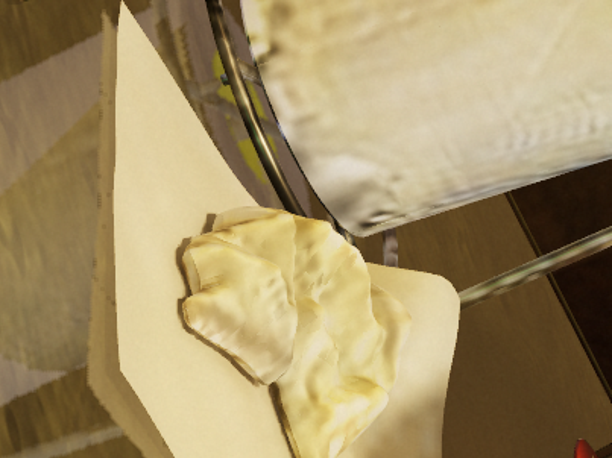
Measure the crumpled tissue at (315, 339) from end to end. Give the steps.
Actual size ≈ 7.0 cm
Edge pixels: (219, 214), (375, 418)
Size in pixels = √((375 - 219)² + (418 - 214)²) = 257 px
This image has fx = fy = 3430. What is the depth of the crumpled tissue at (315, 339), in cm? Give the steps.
Distance from the camera = focal length · actual size / size in pixels = 3430 · 7.0 / 257 = 93.4 cm
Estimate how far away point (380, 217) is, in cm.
99.0
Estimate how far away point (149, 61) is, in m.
0.900
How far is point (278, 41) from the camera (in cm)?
96.8
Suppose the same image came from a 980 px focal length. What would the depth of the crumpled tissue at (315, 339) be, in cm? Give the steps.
Distance from the camera = focal length · actual size / size in pixels = 980 · 7.0 / 257 = 26.7 cm
